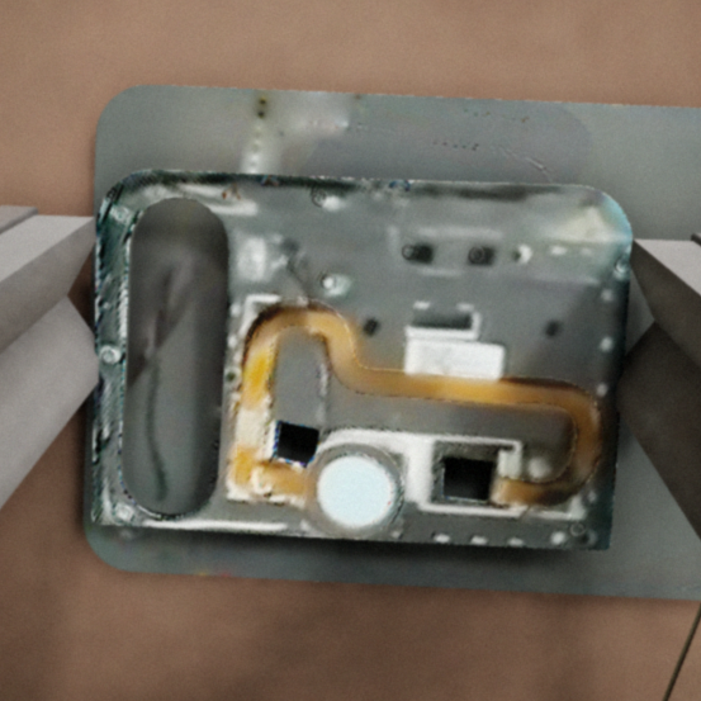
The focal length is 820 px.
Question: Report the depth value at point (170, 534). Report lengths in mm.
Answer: 119

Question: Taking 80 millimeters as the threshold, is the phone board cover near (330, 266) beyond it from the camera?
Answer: yes

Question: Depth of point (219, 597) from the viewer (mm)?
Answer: 121

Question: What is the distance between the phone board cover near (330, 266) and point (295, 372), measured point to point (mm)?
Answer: 14

